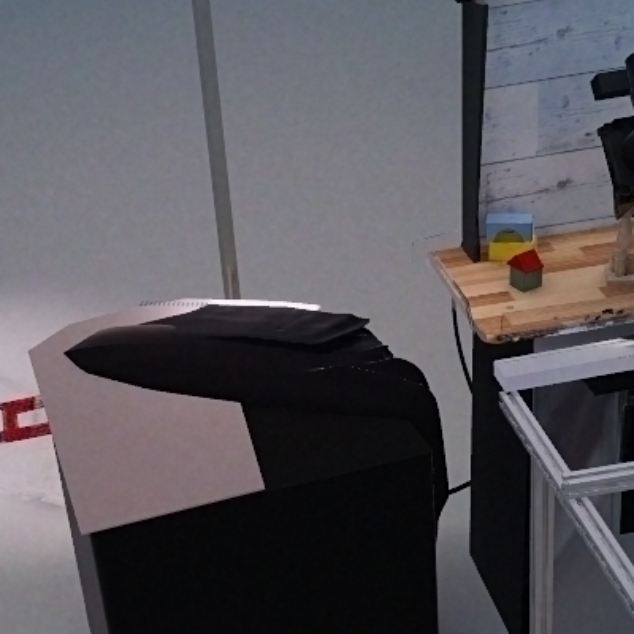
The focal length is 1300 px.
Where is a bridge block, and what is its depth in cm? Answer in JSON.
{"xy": [523, 227], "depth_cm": 172.9}
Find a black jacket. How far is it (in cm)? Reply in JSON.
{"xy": [346, 355], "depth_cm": 164.1}
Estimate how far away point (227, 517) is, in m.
1.461
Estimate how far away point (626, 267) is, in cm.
166.1
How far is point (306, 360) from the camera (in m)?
1.641
